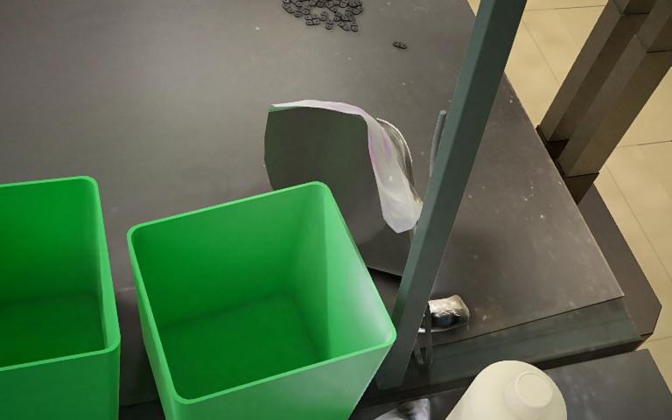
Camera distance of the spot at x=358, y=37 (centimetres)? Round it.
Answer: 127
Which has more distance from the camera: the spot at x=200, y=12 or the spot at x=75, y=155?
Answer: spot at x=200, y=12
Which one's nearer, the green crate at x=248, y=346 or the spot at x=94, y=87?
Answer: green crate at x=248, y=346
